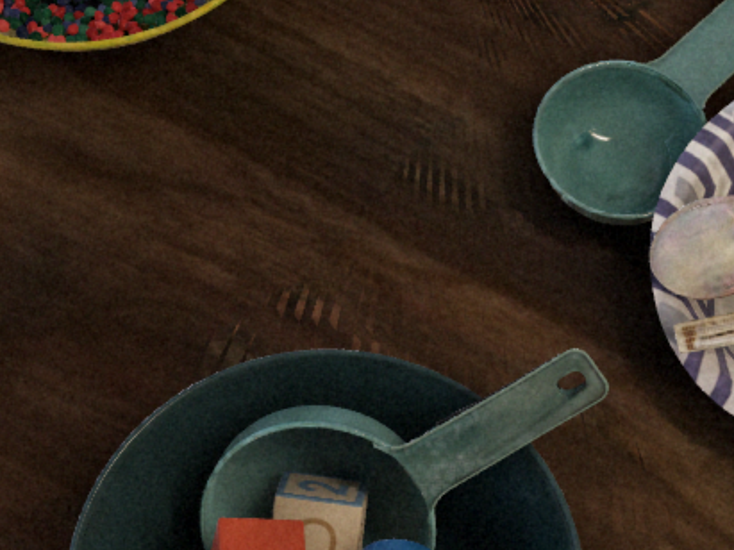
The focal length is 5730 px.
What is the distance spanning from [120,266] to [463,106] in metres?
0.138

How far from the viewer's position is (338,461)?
78.53 inches

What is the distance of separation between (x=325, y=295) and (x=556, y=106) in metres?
0.106

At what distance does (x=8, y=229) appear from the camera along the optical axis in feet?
6.763

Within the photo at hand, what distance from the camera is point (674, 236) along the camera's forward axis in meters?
2.004

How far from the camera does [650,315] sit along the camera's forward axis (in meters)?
2.042

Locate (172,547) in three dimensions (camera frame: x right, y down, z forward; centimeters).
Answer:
(-6.8, 9.5, 199.8)

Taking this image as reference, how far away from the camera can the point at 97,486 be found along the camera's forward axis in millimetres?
1953

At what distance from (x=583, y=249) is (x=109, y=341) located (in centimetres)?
17.2

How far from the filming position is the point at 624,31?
2082 millimetres

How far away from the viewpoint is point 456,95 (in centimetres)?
207.5

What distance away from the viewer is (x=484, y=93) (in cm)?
207.5

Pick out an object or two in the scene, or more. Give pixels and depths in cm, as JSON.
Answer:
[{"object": "light spoon", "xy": [715, 247], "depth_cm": 199.8}, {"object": "teal measuring cup", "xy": [308, 434], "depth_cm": 199.1}, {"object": "teal scoop", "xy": [590, 158], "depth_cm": 206.0}]

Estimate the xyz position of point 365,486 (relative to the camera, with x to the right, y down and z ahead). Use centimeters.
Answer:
(-0.1, 7.3, 198.9)
